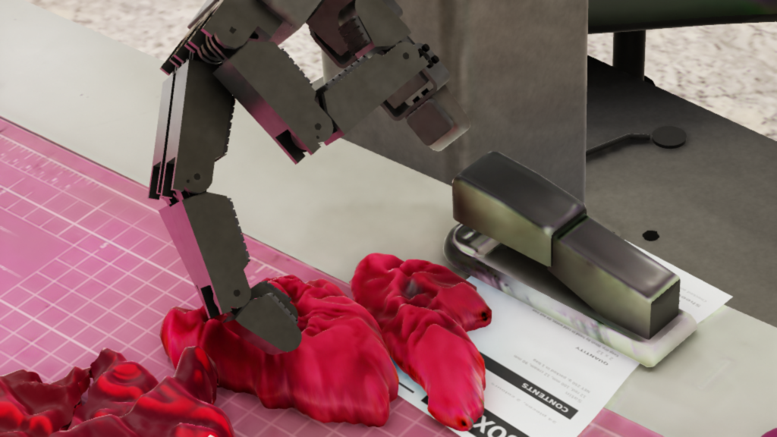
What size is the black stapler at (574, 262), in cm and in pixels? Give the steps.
Physical size: about 12.9 cm
Endpoints: (452, 195), (695, 329)
Size in pixels = sqrt((695 - 452)^2 + (329 - 195)^2) = 277 px
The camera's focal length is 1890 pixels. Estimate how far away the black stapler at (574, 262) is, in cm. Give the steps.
Depth = focal length * physical size / size in pixels = 1890 * 12.9 / 277 = 88.0 cm
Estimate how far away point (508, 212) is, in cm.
86.5
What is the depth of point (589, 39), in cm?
242.8
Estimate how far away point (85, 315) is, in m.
0.89
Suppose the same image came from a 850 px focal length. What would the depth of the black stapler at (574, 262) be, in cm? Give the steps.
Depth = focal length * physical size / size in pixels = 850 * 12.9 / 277 = 39.6 cm
